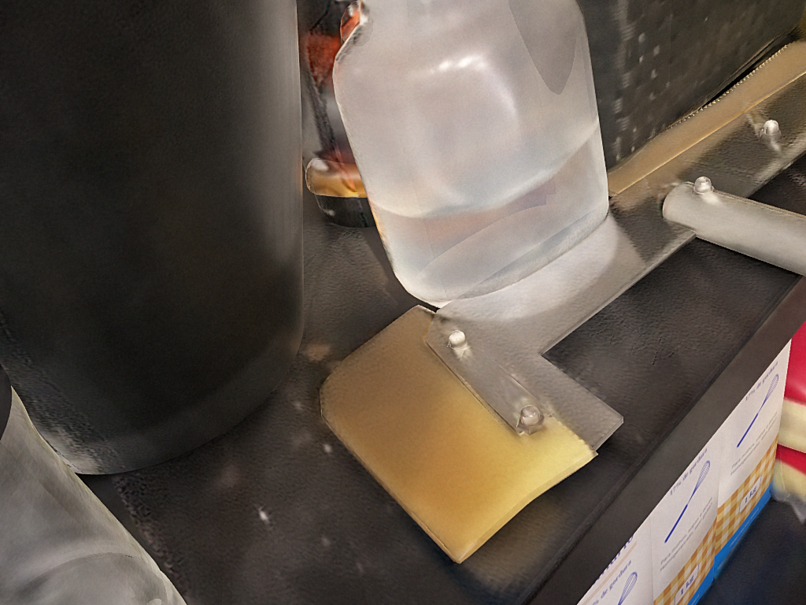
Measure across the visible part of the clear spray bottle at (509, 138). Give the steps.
True size ≈ 8.8 cm
Edge pixels: (355, 160), (599, 126)
Size in the image = sqrt((599 - 355)^2 + (160 - 126)^2) = 246 px
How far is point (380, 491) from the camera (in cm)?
25.5
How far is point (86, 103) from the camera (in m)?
0.174
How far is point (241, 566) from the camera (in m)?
0.244
